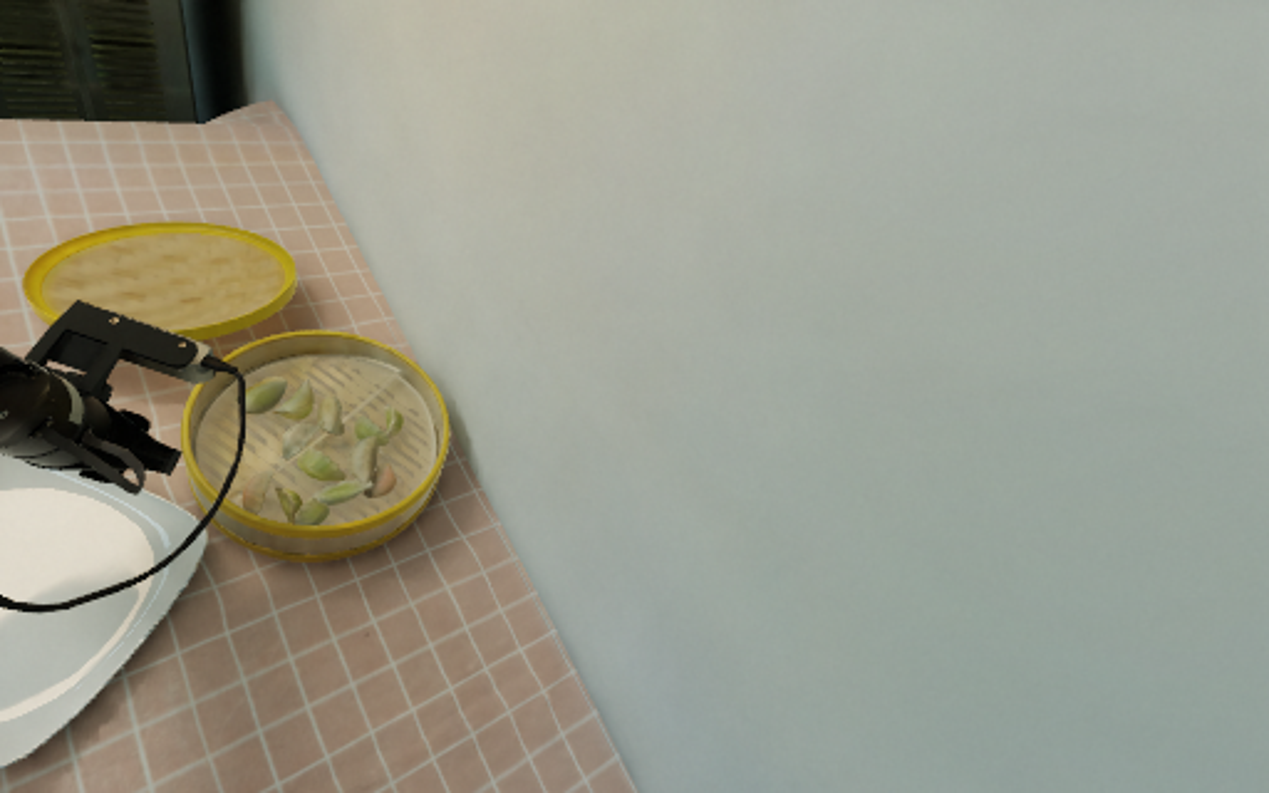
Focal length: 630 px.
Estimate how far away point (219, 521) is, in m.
0.617
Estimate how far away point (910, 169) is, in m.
0.287
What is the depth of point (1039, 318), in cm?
26.1
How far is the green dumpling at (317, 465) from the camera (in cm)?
65.7
